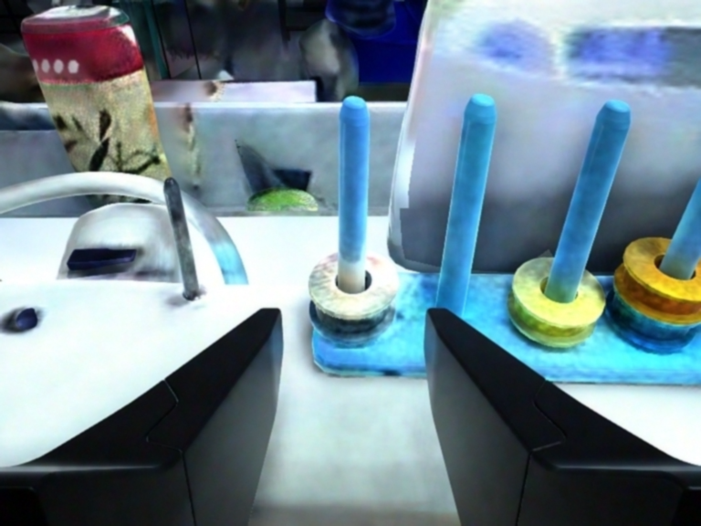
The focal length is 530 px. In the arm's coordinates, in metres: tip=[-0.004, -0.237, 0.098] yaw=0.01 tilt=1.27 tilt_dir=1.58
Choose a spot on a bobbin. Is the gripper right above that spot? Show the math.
Bobbin: pixel (365, 319)
Where the gripper would land: (353, 394)
Gap right in the picture ≈ 0.003 m
Gap up in the picture ≈ 0.012 m
Picture right, in the arm's axes = (cos(yaw), sin(yaw)) = (cos(0.01), sin(0.01)) = (1.000, 0.010)
Picture up, in the arm's axes = (-sin(yaw), cos(yaw)) = (-0.010, 1.000)
Move = gap right × picture right + gap up × picture up = 0.003 × (1.000, 0.010) + 0.012 × (-0.010, 1.000) = (0.003, 0.012) m
Target = tip + move = (-0.004, -0.237) + (0.003, 0.012) = (-0.001, -0.225) m
Distance to move = √(0.003² + 0.012²) = 0.012 m
Lined up (within 0.02 m)? 0.012 < 0.02, so yes
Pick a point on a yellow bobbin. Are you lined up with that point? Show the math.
Yellow bobbin: pixel (589, 299)
Where the gripper would land: (353, 394)
Gap right in the picture ≈ 0.059 m
Gap up in the picture ≈ 0.017 m
Picture right, in the arm's axes = (cos(yaw), sin(yaw)) = (cos(0.01), sin(0.01)) = (1.000, 0.010)
Picture up, in the arm's axes = (-sin(yaw), cos(yaw)) = (-0.010, 1.000)
Move = gap right × picture right + gap up × picture up = 0.059 × (1.000, 0.010) + 0.017 × (-0.010, 1.000) = (0.059, 0.018) m
Target = tip + move = (-0.004, -0.237) + (0.059, 0.018) = (0.055, -0.219) m
Distance to move = √(0.059² + 0.018²) = 0.062 m
Lined up (within 0.02 m)? 0.062 ≥ 0.02, so no
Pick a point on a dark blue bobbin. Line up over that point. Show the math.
Dark blue bobbin: pixel (656, 340)
Where the gripper would land: (353, 394)
Gap right in the picture ≈ 0.075 m
Gap up in the picture ≈ 0.010 m
Picture right, in the arm's axes = (cos(yaw), sin(yaw)) = (cos(0.01), sin(0.01)) = (1.000, 0.010)
Picture up, in the arm's axes = (-sin(yaw), cos(yaw)) = (-0.010, 1.000)
Move = gap right × picture right + gap up × picture up = 0.075 × (1.000, 0.010) + 0.010 × (-0.010, 1.000) = (0.075, 0.011) m
Target = tip + move = (-0.004, -0.237) + (0.075, 0.011) = (0.071, -0.226) m
Distance to move = √(0.075² + 0.011²) = 0.076 m
Already lined up (within 0.02 m)? 0.076 ≥ 0.02, so no
